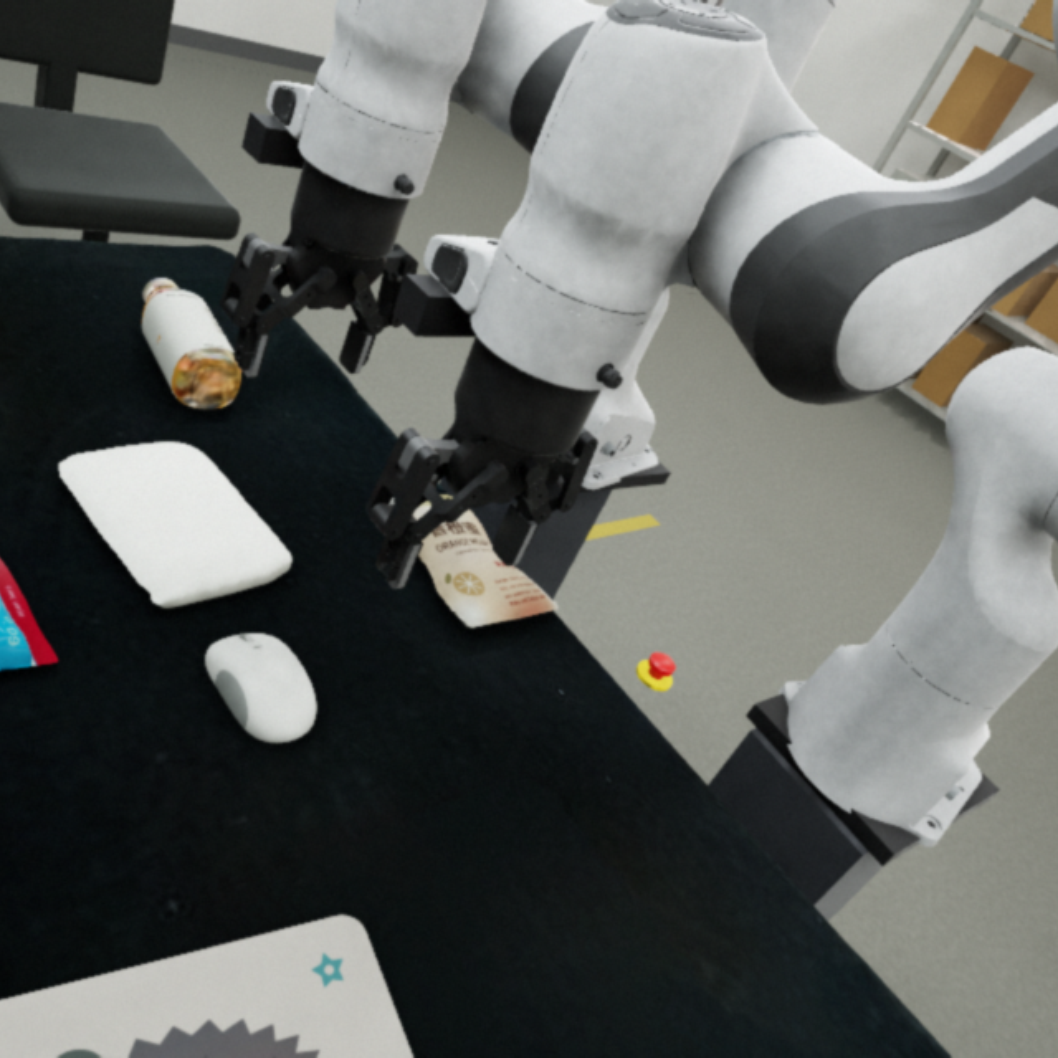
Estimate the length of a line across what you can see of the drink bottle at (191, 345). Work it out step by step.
Physical span: about 7.0 cm
Edges: (158, 363), (221, 330)
Apparent span = sqrt((221 - 158)^2 + (363 - 330)^2) = 71 px
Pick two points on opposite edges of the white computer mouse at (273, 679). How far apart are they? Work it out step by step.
Physical span: about 5.9 cm
Edges: (229, 707), (300, 662)
Apparent span = sqrt((300 - 229)^2 + (707 - 662)^2) = 84 px
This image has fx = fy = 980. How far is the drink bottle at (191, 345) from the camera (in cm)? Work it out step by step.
Depth = focal length * physical span / apparent span = 980 * 7.0 / 71 = 96.6 cm
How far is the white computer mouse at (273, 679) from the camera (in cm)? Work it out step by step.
Depth = focal length * physical span / apparent span = 980 * 5.9 / 84 = 68.8 cm
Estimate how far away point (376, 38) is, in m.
0.586
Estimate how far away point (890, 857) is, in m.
0.822
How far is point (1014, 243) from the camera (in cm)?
42.7
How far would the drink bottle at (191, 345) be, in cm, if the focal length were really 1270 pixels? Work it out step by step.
Depth = focal length * physical span / apparent span = 1270 * 7.0 / 71 = 125.2 cm
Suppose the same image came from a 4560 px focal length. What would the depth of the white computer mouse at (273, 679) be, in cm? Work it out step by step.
Depth = focal length * physical span / apparent span = 4560 * 5.9 / 84 = 320.3 cm
